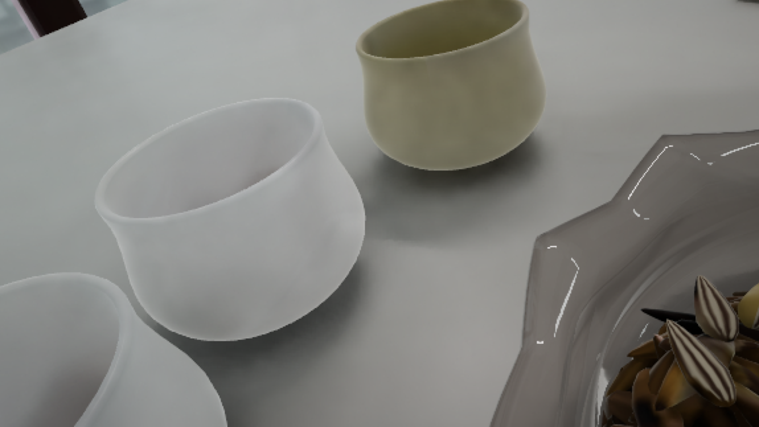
The physical width of the white cup near (218,212) comes out to 69 mm.
The estimated distance from the striped sunflower seed near (712,385) to the white cup near (218,212) is 108 mm.
Measured from the camera, the farther of the striped sunflower seed near (712,385) and the white cup near (218,212) is the white cup.
